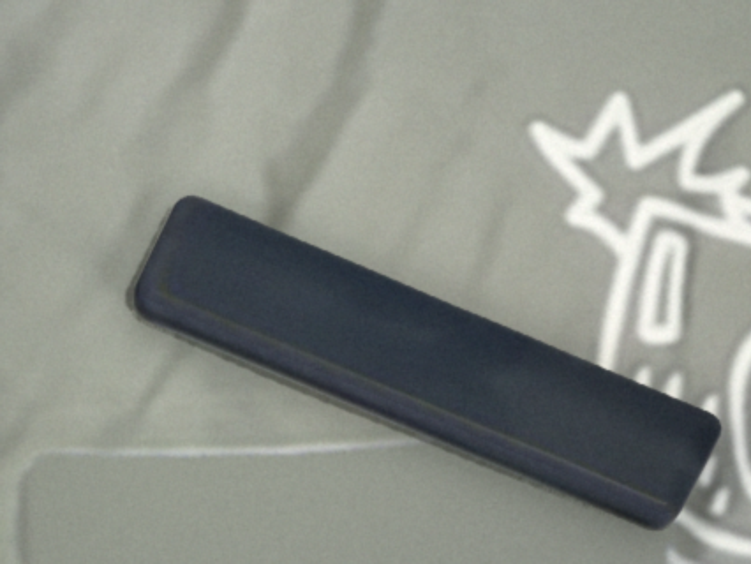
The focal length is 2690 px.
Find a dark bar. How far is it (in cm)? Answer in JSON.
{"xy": [404, 363], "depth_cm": 74.2}
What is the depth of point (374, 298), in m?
0.748
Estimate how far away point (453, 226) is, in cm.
77.8
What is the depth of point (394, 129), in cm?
78.4
